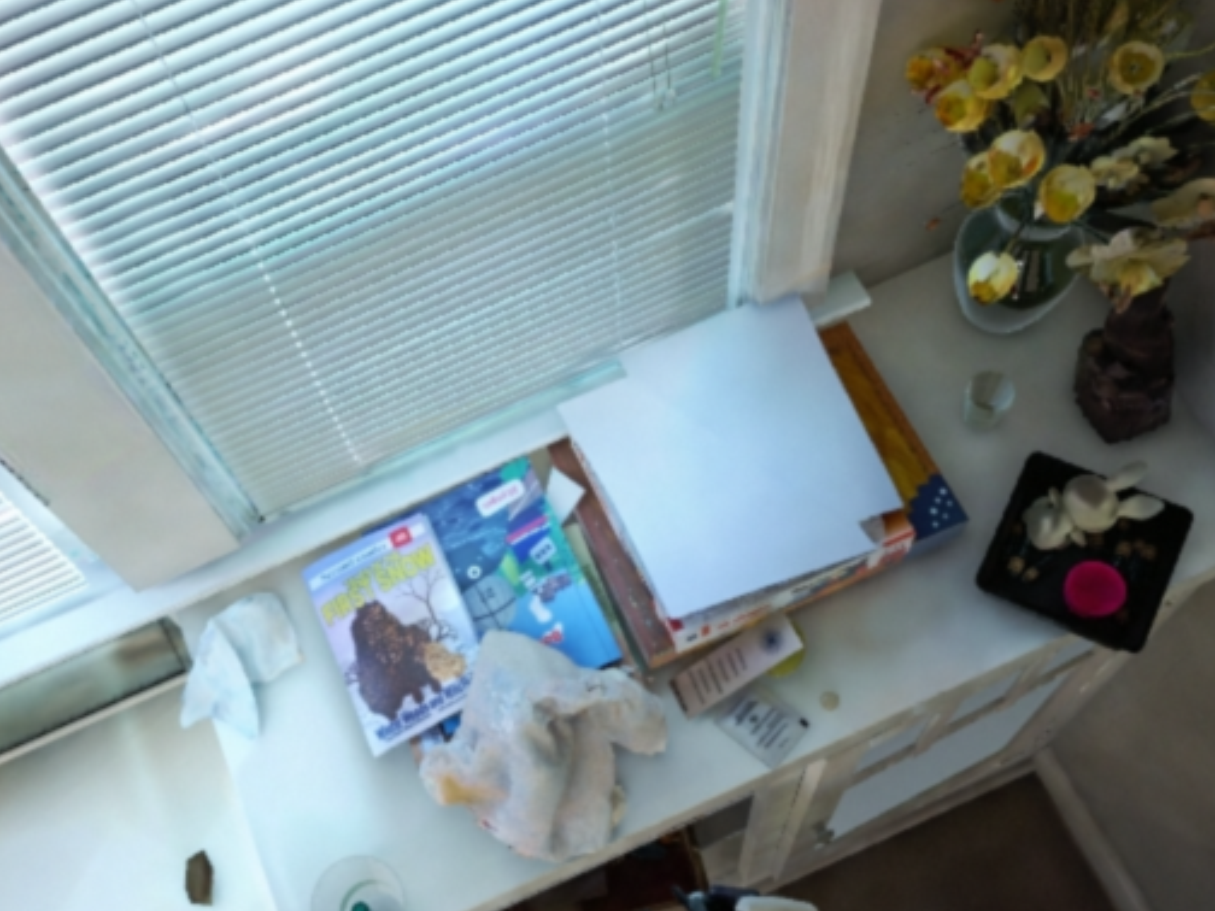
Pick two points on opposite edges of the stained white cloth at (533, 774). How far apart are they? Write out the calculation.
Real size ≈ 19.1 cm
Endpoints: (501, 840), (586, 667)
Size in pixels = √((586 - 501)² + (840 - 667)²) = 193 px
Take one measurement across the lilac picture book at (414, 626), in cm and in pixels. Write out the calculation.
Real size ≈ 15.2 cm
Endpoints: (336, 660), (464, 606)
Size in pixels = √((464 - 336)² + (660 - 606)²) = 139 px
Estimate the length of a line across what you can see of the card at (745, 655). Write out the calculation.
Real size ≈ 15.0 cm
Endpoints: (677, 700), (792, 626)
Size in pixels = √((792 - 677)² + (700 - 626)²) = 137 px
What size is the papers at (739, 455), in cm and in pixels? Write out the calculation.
Real size ≈ 27.1 cm
Endpoints: (620, 515), (850, 401)
Size in pixels = √((850 - 620)² + (515 - 401)²) = 257 px
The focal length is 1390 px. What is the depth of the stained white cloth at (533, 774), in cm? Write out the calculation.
Distance = focal length × real size / size in pixels = 1390 × 19.1 / 193 = 137.6 cm
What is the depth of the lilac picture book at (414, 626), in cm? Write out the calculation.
Distance = focal length × real size / size in pixels = 1390 × 15.2 / 139 = 152.0 cm
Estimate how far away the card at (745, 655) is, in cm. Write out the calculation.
Distance = focal length × real size / size in pixels = 1390 × 15.0 / 137 = 152.2 cm
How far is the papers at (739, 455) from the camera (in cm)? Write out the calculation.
Distance = focal length × real size / size in pixels = 1390 × 27.1 / 257 = 146.6 cm
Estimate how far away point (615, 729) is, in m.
1.405
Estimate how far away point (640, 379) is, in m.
1.496
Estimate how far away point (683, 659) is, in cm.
149.8
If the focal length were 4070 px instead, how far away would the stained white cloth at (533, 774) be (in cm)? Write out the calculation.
Distance = focal length × real size / size in pixels = 4070 × 19.1 / 193 = 402.8 cm
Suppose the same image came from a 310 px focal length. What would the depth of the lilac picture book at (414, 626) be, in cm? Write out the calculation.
Distance = focal length × real size / size in pixels = 310 × 15.2 / 139 = 33.9 cm
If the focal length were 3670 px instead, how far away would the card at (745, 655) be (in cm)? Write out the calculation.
Distance = focal length × real size / size in pixels = 3670 × 15.0 / 137 = 401.8 cm
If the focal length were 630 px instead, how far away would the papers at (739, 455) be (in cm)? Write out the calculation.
Distance = focal length × real size / size in pixels = 630 × 27.1 / 257 = 66.4 cm
